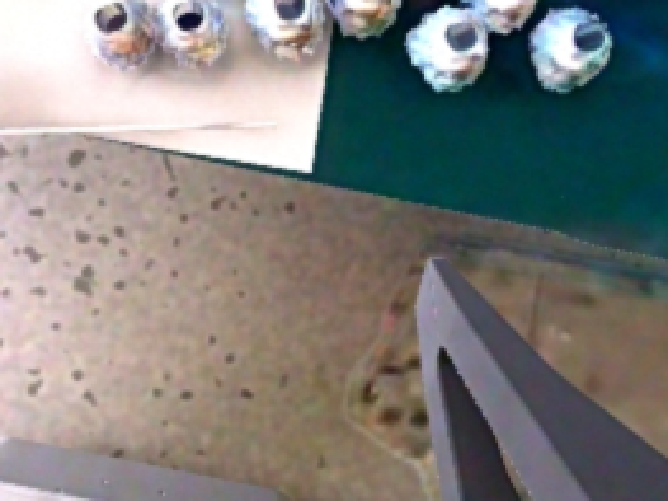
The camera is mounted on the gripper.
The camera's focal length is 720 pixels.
shallower of the spot at <527, 436> and the spot at <74, 69>: spot at <527, 436>
farther from camera (the spot at <506, 377> vs the spot at <181, 13>): spot at <181, 13>
the spot at <234, 110> distance to camera (cm): 38.1
